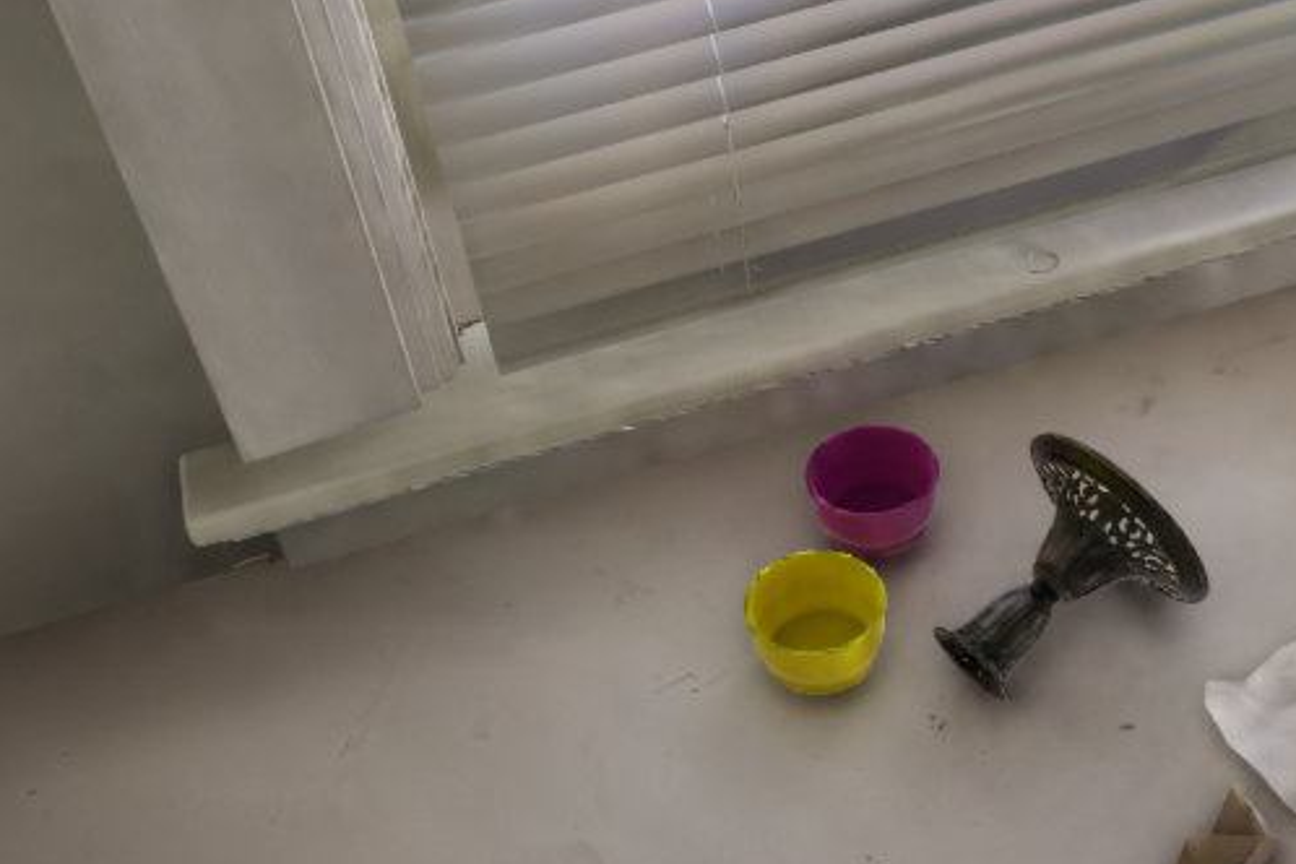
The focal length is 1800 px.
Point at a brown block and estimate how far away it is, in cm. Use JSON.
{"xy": [1253, 836], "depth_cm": 65.1}
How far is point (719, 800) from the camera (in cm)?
72.5
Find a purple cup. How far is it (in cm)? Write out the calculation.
Position in the image: (865, 498)
Edge pixels: (859, 427), (895, 553)
Span in the image = sqrt((895 - 859)^2 + (553 - 427)^2) = 131 px
Real span: about 6.2 cm
Distance from the camera = focal length * real span / span in the image = 1800 * 6.2 / 131 = 85.2 cm
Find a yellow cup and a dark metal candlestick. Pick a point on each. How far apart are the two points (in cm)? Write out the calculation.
Yellow cup: at (800, 636), depth: about 77.6 cm
Dark metal candlestick: at (1081, 558), depth: about 72.2 cm
Offset across the image: about 11.4 cm
Depth offset = 77.6 - 72.2 = 5.4 cm
Straight-line distance = sqrt(offset across the image^2 + depth offset^2) = sqrt(11.4^2 + 5.4^2) = 12.6 cm
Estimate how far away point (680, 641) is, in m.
0.788
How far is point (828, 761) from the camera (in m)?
0.730
